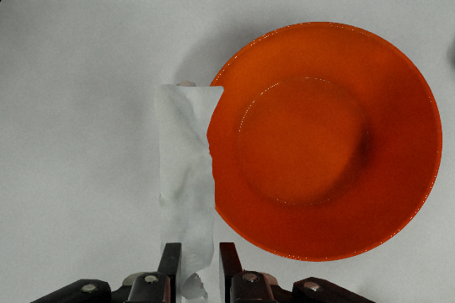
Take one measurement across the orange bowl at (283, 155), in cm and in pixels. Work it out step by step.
Real size ≈ 17.7 cm
Edges: (311, 22), (339, 260)
Size in pixels = √((339 - 311)² + (260 - 22)²) = 240 px
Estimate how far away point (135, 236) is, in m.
0.353
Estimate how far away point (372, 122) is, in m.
0.304
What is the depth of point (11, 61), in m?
0.361
